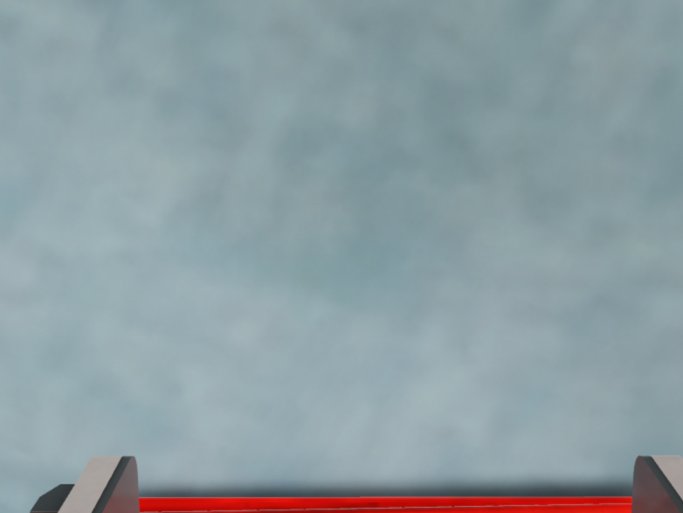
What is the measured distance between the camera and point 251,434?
27.3 cm

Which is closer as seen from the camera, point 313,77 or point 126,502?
point 126,502

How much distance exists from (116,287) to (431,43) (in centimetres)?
9.8

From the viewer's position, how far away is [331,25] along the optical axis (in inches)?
9.97

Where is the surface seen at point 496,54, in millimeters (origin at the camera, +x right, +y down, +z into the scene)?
(37, -48, 254)

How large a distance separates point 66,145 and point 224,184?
0.039 metres

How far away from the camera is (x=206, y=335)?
268 millimetres

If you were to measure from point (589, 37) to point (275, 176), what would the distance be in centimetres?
8.2

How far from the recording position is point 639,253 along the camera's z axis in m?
0.263

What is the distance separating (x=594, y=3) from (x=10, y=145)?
5.67 inches

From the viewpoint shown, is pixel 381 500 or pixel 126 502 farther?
pixel 381 500

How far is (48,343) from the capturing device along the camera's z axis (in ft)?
0.882

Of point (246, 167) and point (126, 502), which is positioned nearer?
point (126, 502)

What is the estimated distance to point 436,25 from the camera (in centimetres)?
25.3

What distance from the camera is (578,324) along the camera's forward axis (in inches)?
10.51

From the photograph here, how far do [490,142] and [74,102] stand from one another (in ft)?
0.331

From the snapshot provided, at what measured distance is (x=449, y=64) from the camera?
0.255m

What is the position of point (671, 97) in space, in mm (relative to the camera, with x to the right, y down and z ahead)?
(79, -38, 256)

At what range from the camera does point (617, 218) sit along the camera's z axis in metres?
0.262

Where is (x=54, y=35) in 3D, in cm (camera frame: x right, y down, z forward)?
(-6.8, -5.3, 25.4)

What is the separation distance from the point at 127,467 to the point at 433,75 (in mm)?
125
